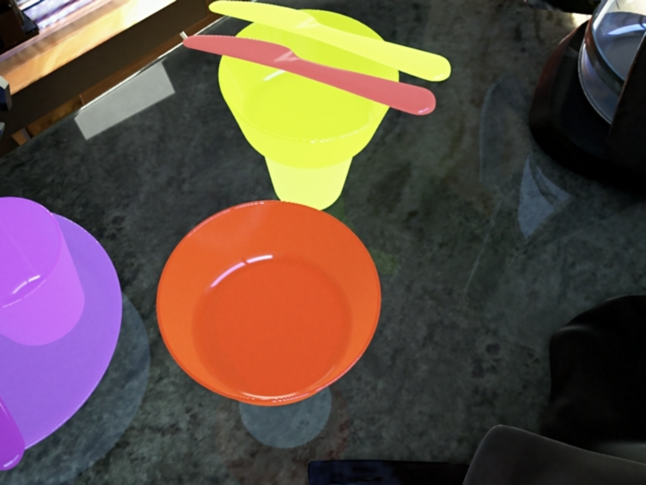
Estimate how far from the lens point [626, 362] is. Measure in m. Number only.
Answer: 0.455
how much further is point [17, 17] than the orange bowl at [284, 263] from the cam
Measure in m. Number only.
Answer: 0.286
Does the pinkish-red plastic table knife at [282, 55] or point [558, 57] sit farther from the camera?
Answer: point [558, 57]
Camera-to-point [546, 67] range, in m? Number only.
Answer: 0.617
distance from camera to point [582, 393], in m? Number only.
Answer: 0.452
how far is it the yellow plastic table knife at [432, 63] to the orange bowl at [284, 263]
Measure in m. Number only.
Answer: 0.164
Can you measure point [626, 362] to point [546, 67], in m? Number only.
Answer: 0.298
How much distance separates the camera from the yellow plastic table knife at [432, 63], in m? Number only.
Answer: 0.430
